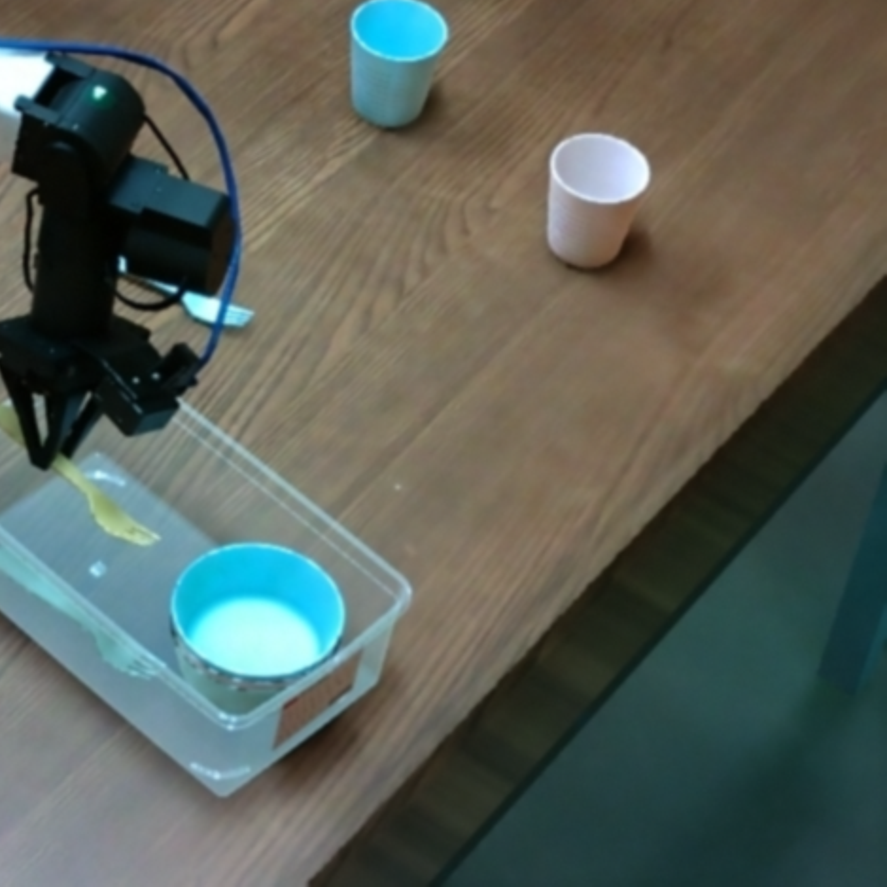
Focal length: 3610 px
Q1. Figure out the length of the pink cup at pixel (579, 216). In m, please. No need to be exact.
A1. 0.1

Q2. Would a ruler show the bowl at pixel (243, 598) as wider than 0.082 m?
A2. yes

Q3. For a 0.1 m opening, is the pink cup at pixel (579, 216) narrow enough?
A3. yes

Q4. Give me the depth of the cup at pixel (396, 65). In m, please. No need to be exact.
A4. 2.9

